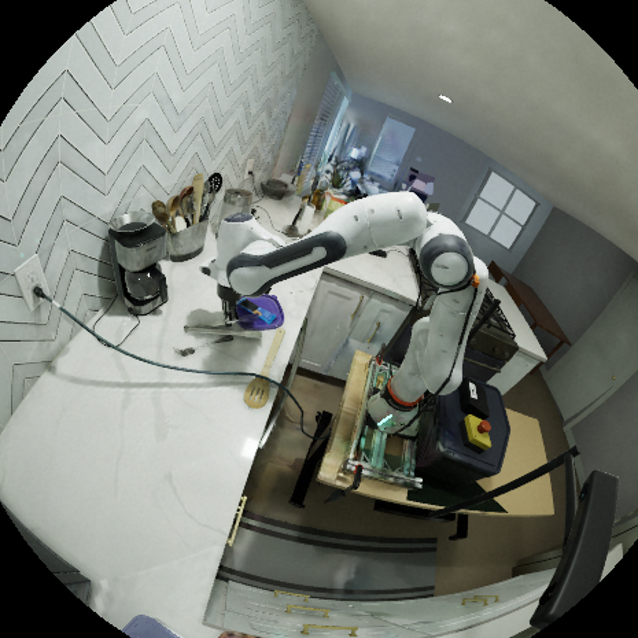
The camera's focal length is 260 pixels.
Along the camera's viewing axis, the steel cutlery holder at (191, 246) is 92 cm out.
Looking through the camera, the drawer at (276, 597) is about 63 cm away.
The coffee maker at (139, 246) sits 54 cm from the camera.
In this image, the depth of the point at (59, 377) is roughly 44 cm.
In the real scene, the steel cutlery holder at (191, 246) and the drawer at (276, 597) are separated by 148 cm, point to point.
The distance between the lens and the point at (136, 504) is 35 cm.
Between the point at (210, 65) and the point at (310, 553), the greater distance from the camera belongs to the point at (310, 553).
